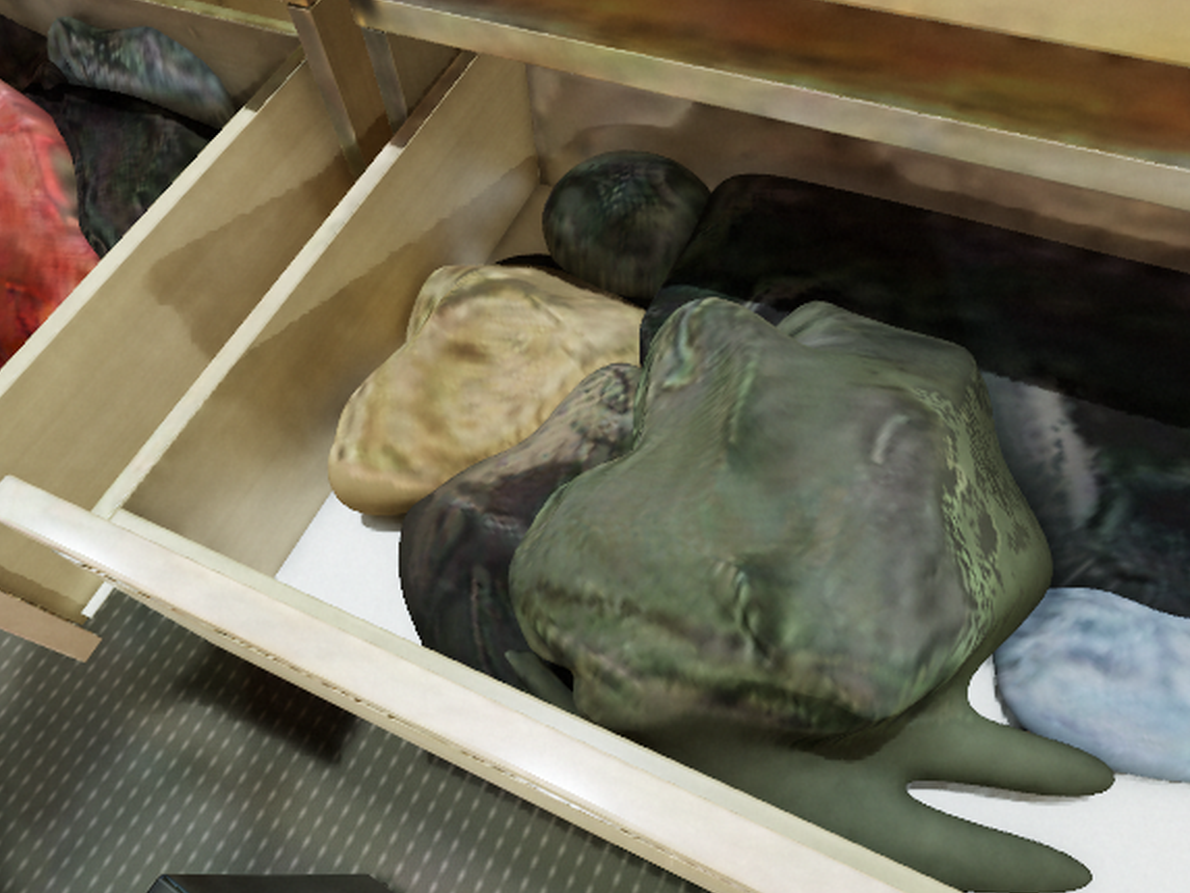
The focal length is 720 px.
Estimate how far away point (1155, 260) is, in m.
0.461
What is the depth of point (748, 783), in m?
0.331
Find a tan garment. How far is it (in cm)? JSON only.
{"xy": [516, 320], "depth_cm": 44.9}
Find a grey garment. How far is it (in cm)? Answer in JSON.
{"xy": [156, 77], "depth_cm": 57.0}
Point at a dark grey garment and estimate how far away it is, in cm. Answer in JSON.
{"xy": [590, 221], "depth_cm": 48.9}
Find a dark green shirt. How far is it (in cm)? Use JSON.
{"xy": [867, 476], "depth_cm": 27.0}
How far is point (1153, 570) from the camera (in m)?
0.369
